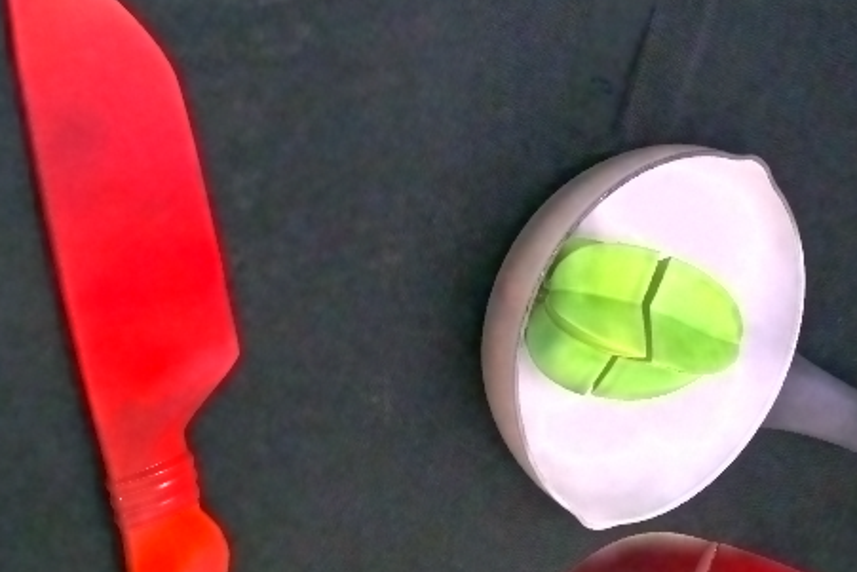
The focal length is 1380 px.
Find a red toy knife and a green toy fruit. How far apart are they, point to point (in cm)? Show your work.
Red toy knife: pixel (135, 251), depth ≈ 33.2 cm
Green toy fruit: pixel (690, 324), depth ≈ 41.8 cm
Gap in the image plane ≈ 13.8 cm
Depth gap = 41.8 - 33.2 = 8.6 cm
Distance = √(gap in the image plane² + depth gap²) = √(13.8² + 8.6²) = 16.3 cm
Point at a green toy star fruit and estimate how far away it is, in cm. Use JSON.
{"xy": [601, 295], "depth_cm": 39.9}
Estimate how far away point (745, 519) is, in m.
0.537
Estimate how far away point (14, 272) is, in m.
0.319
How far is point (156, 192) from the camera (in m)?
0.331
